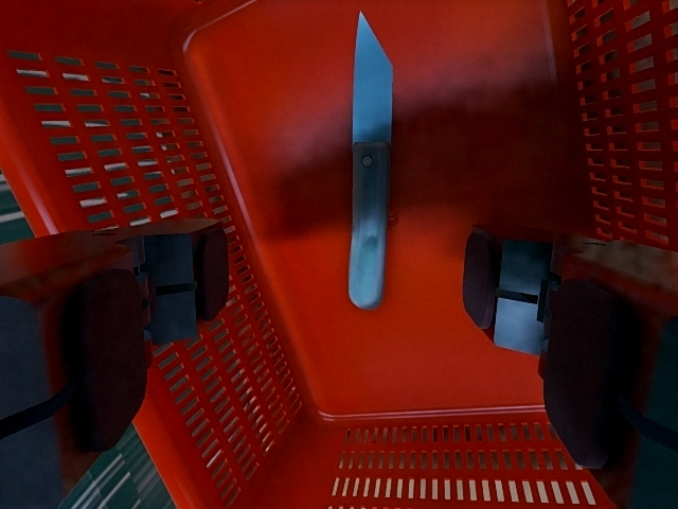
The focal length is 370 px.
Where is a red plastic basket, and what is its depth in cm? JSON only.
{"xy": [287, 80], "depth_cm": 20.8}
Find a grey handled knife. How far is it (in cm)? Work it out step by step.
Pixel: (364, 180)
Opposite edges: (365, 309), (374, 35)
Apparent size = sqrt((374 - 365)^2 + (309 - 35)^2) = 274 px
True size ≈ 15.0 cm
Distance from the camera = focal length * true size / apparent size = 370 * 15.0 / 274 = 20.3 cm
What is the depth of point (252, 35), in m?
0.206
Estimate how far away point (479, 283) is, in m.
0.122
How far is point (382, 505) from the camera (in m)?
0.216
